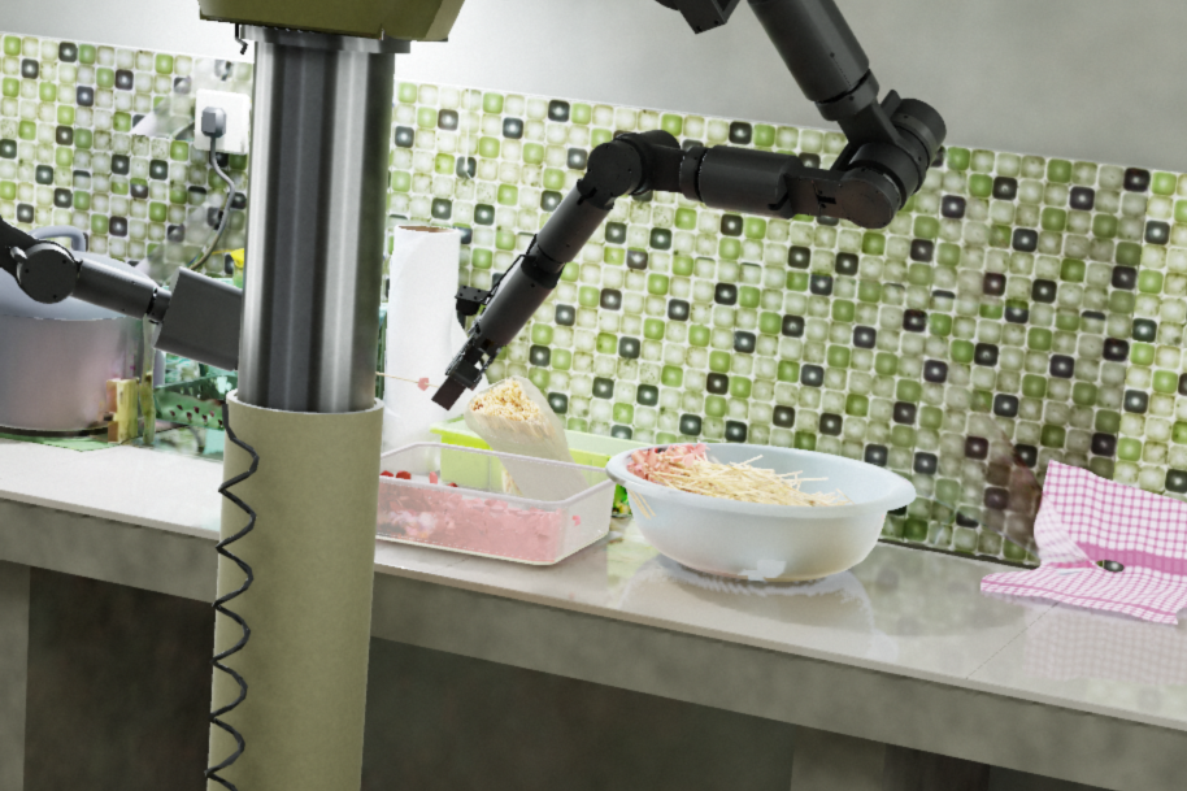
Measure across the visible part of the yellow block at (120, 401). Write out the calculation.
True size ~ 8.3 cm
Endpoints: (119, 441), (121, 378)
Apparent size = sqrt((121 - 119)**2 + (441 - 378)**2) = 63 px
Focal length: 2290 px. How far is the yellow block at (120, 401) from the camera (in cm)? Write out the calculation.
Distance = focal length * true size / apparent size = 2290 * 8.3 / 63 = 301.7 cm
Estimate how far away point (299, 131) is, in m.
2.214
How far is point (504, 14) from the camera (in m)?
2.948
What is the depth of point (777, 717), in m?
2.362
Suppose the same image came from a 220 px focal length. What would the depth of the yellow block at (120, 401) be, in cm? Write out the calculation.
Distance = focal length * true size / apparent size = 220 * 8.3 / 63 = 29.0 cm
